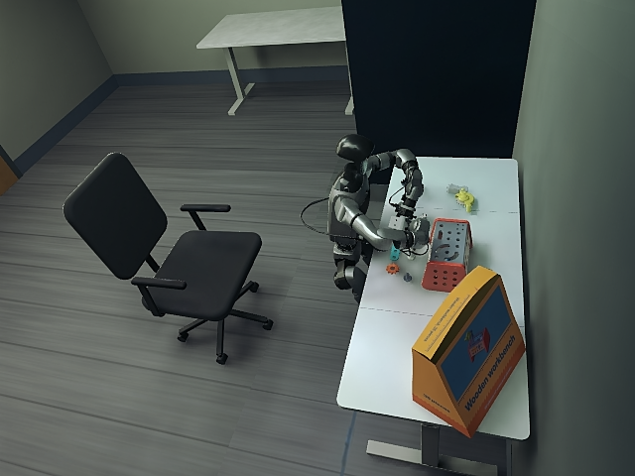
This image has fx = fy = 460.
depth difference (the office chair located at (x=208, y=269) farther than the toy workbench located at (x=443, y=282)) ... 0.66 meters
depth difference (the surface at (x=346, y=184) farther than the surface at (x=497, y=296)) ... 0.32 meters
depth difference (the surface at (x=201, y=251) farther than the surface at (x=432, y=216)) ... 0.42 meters
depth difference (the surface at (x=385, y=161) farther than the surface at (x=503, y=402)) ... 0.44 meters
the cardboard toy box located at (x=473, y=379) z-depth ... 1.40 meters
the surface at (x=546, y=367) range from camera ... 1.33 meters
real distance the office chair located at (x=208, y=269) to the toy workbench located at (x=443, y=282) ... 1.24 meters
